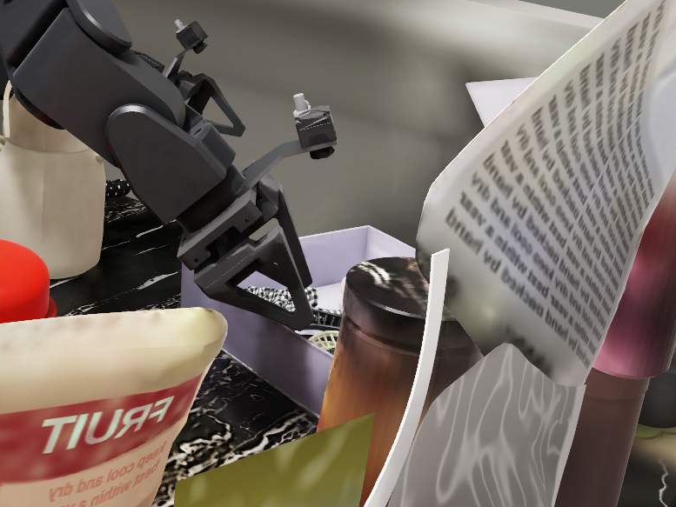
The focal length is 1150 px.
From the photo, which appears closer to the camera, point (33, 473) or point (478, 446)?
point (33, 473)

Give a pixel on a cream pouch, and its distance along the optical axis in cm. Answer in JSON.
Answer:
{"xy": [56, 422], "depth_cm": 42.4}

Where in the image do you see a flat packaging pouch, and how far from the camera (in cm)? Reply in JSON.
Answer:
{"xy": [513, 276], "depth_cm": 50.0}

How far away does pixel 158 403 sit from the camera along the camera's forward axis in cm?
44.8

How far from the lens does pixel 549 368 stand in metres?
0.54

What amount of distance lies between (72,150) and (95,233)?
85mm

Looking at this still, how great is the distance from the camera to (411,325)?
55.3cm

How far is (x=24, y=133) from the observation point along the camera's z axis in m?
1.04

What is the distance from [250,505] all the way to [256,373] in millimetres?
486

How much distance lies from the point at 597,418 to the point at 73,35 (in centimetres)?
40.9

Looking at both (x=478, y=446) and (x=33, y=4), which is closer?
(x=478, y=446)

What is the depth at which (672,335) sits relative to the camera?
0.66m

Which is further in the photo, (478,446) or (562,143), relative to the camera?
(562,143)

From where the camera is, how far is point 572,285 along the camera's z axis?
0.54 meters

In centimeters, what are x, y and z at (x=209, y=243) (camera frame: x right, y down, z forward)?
(-8.7, -0.6, 77.1)

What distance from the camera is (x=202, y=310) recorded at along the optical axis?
46.2 cm

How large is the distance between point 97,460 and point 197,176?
1.154ft

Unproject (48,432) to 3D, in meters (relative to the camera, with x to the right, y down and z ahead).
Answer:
(-0.107, 0.066, 0.424)

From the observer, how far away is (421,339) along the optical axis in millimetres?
555
